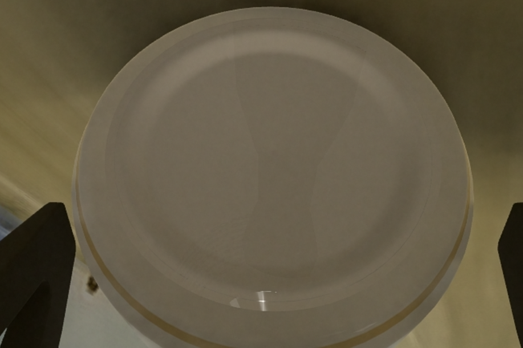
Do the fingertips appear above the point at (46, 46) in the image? No.
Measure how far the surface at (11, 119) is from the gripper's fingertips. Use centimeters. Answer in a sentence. The separation between the fingertips and the surface at (11, 119) measures 9.8 cm.
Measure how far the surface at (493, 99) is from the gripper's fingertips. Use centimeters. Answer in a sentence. The separation between the fingertips and the surface at (493, 99) measures 4.9 cm.
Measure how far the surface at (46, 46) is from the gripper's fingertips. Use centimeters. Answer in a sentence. The separation between the fingertips and the surface at (46, 46) measures 7.0 cm.
